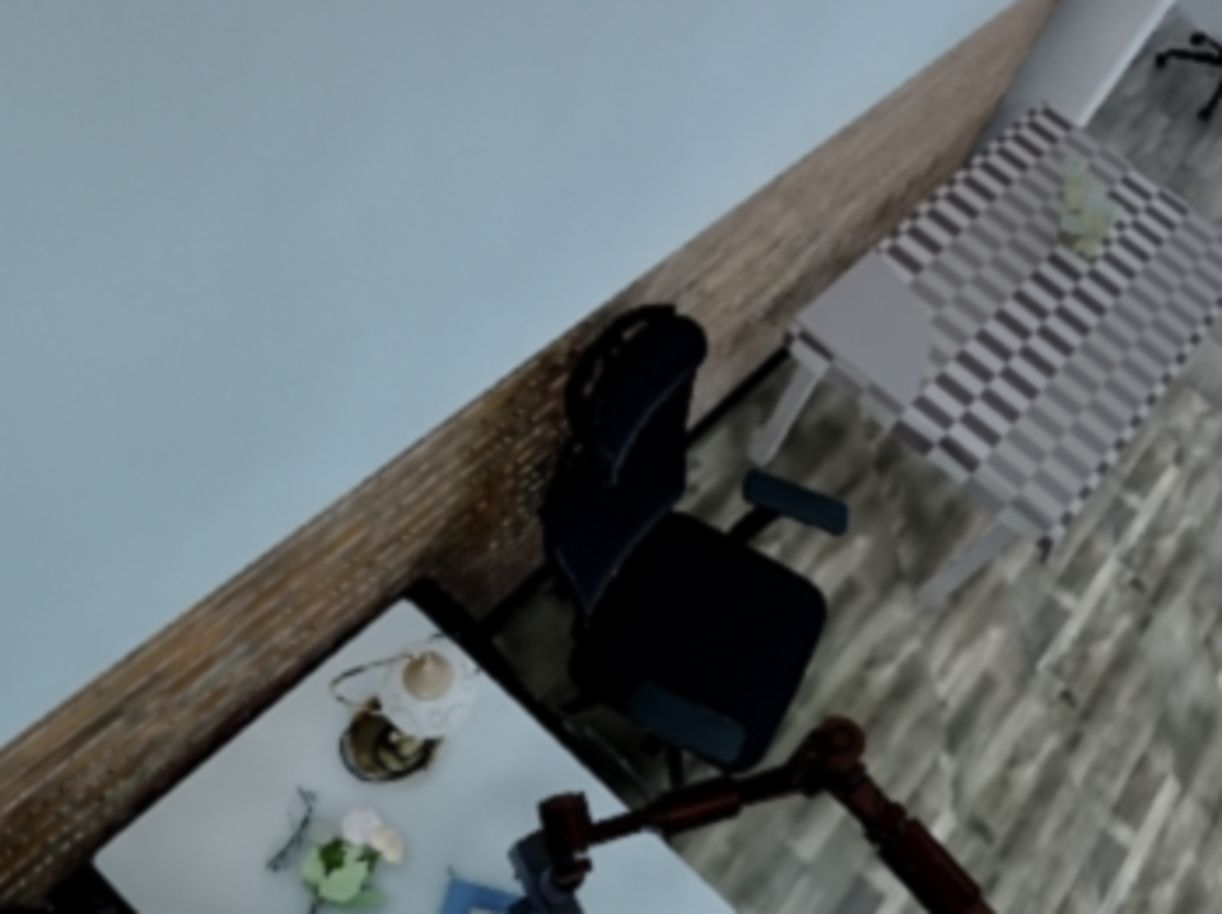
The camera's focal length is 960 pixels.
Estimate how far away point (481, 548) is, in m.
2.010
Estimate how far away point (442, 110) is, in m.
0.747
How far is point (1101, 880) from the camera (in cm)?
256.8
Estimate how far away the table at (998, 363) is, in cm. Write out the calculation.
Physical span ≈ 80.3 cm
Endpoints: (858, 261), (1120, 451)
Span in pixels = √((1120 - 858)² + (451 - 261)²) = 324 px
Distance from the camera = focal length · physical span / span in pixels = 960 · 80.3 / 324 = 237.9 cm
